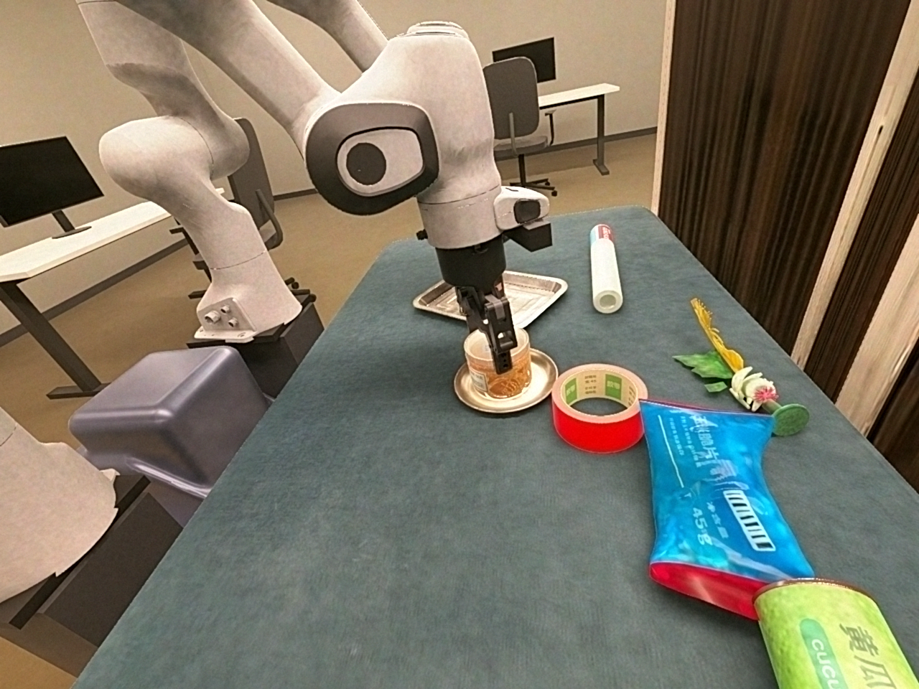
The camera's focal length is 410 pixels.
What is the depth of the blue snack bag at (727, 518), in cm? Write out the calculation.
Physical size ~ 16.1 cm
Edge pixels: (721, 411), (734, 612)
Apparent size = sqrt((734 - 721)**2 + (612 - 411)**2) = 201 px
Depth = focal length * physical size / apparent size = 410 * 16.1 / 201 = 32.8 cm
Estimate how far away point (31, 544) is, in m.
0.412
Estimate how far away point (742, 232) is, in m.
1.092
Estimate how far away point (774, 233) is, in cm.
101.8
